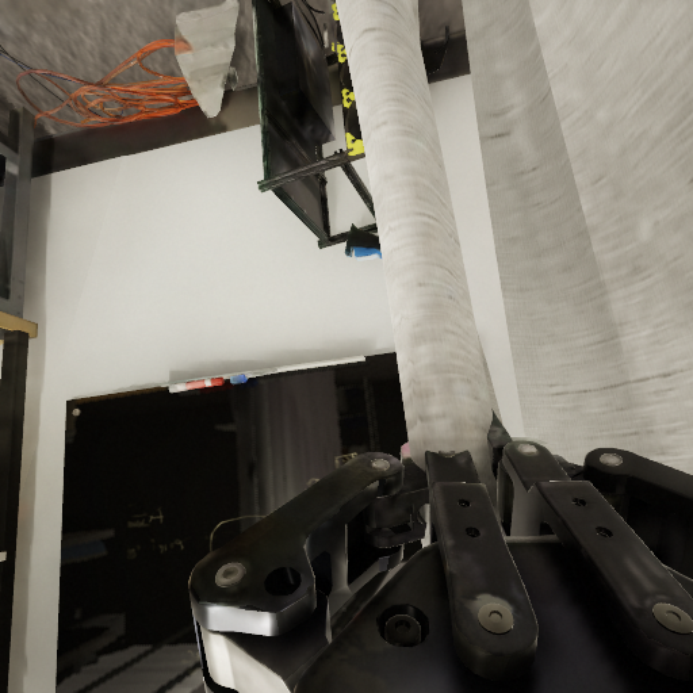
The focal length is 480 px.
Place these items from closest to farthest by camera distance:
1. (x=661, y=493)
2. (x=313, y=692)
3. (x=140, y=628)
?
(x=313, y=692)
(x=661, y=493)
(x=140, y=628)

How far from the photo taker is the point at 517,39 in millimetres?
279

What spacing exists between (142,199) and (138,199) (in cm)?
1.5

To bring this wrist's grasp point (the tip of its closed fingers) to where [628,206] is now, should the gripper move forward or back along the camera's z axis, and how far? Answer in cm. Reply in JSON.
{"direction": "forward", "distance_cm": 3.6}

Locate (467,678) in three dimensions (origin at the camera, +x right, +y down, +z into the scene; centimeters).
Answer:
(1.7, 4.8, 6.9)

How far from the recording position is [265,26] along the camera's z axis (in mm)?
1226

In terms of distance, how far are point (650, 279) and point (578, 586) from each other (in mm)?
162

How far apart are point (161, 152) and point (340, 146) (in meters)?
0.622

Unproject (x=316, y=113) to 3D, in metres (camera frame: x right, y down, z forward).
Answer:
(-0.083, -0.635, 1.310)

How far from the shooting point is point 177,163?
5.243ft

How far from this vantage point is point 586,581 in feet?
0.280

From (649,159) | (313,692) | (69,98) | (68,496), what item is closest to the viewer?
(313,692)

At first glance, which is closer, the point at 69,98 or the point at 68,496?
the point at 68,496

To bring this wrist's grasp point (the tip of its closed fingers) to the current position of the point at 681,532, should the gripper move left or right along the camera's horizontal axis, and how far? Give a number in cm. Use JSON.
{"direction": "right", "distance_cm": 3.5}

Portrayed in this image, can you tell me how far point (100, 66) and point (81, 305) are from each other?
73.5cm

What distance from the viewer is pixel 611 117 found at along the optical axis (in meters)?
0.213

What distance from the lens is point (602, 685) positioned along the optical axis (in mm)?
67

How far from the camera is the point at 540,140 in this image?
0.258 meters

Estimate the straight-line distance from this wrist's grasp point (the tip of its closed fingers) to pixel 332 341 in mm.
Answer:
1166

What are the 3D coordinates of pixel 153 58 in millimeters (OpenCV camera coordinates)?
(-590, -879, 1472)

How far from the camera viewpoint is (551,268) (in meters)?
0.240

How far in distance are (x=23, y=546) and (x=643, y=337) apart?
165.2cm

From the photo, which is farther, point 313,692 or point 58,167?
point 58,167

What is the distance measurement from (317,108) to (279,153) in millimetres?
247

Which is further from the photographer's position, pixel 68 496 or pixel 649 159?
pixel 68 496

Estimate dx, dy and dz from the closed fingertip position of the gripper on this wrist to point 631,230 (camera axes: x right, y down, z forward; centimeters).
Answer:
(8.4, -7.9, 3.6)

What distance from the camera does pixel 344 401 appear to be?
1.254 meters
